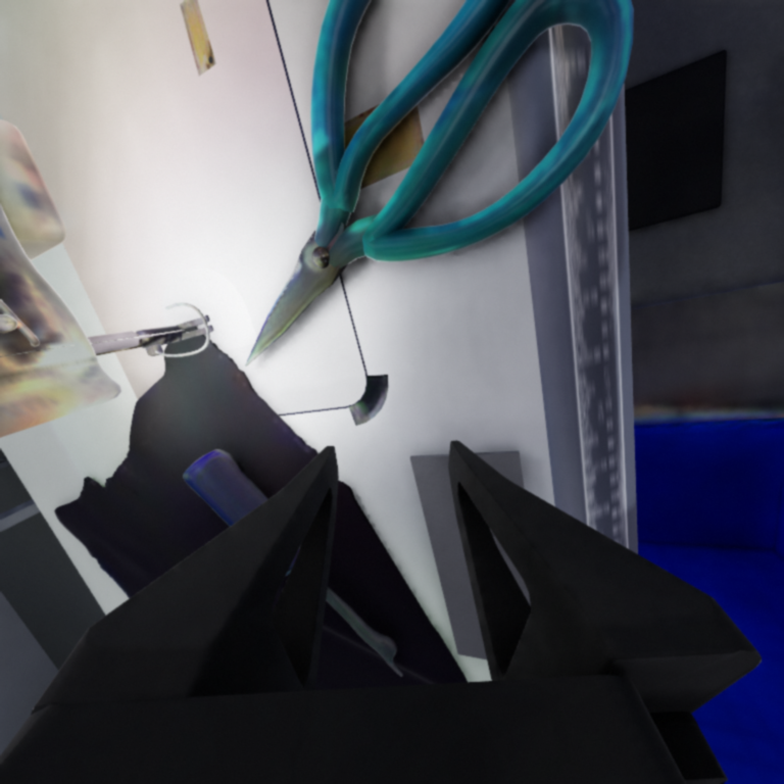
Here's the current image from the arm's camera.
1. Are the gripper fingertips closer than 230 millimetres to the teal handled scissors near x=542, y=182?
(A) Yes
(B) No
(A)
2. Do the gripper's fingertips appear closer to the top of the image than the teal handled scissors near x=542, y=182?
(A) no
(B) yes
(A)
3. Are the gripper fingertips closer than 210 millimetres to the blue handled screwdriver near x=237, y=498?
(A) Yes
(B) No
(A)
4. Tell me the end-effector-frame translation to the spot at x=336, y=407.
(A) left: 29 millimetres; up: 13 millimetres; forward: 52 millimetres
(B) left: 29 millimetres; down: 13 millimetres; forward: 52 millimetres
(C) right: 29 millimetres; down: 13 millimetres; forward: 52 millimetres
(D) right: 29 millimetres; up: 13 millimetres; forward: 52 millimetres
(B)
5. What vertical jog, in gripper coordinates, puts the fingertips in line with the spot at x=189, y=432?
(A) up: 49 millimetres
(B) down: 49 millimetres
(B)
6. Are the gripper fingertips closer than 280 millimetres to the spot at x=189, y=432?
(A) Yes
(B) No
(A)
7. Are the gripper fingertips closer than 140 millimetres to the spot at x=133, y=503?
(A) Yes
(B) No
(B)
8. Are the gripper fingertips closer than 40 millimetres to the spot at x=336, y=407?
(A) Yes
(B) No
(B)
